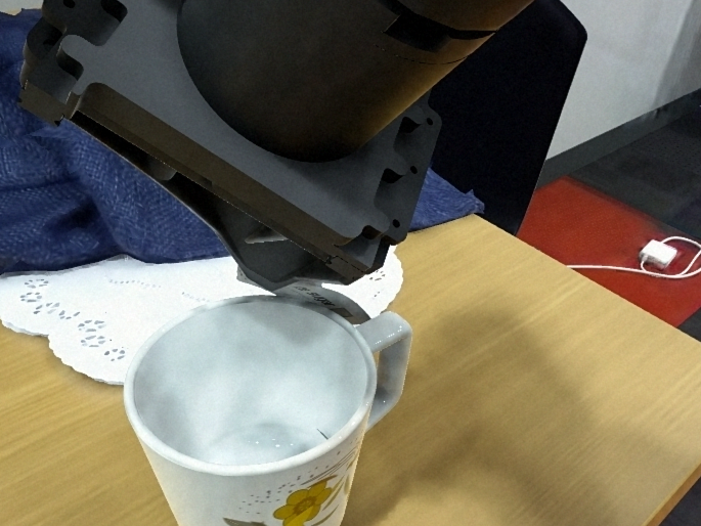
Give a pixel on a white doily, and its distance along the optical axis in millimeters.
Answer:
[154,310], 429 millimeters

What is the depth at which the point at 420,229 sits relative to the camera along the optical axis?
1.684 feet

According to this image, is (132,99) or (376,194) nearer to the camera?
(132,99)

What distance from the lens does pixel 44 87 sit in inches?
5.81

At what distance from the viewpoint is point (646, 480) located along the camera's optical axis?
33.5cm

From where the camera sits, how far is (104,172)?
464mm

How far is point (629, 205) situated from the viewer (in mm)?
1983

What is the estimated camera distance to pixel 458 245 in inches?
19.72

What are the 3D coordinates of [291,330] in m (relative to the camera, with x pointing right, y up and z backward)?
(-0.026, -0.030, -0.311)

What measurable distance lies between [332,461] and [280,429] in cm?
9.8

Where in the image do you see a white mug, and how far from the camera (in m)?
(253, 455), 0.337 m

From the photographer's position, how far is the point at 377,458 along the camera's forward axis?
1.131 feet

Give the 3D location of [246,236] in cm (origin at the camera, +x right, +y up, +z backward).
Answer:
(-3.5, 0.9, -23.6)

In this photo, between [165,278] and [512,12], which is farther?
[165,278]

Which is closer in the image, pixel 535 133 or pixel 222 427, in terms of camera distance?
pixel 222 427

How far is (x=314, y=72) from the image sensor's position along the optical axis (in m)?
0.140

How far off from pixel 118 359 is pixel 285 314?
0.132m

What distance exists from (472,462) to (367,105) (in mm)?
244

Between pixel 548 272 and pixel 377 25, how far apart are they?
37.8cm
